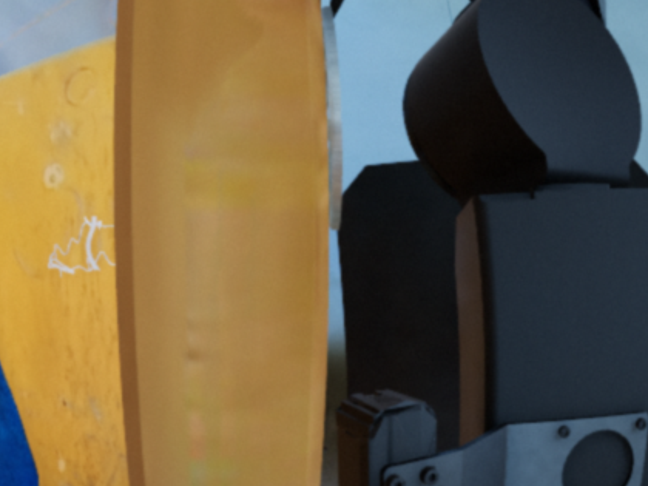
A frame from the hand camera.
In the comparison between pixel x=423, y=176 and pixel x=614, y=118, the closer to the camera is pixel x=614, y=118.
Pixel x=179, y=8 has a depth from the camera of 41 millimetres.
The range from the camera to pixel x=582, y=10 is 247 millimetres.
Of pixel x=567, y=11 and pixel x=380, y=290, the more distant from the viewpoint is pixel x=380, y=290.
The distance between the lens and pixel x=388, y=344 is 800 millimetres.
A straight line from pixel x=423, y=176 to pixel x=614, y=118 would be 577 millimetres long.
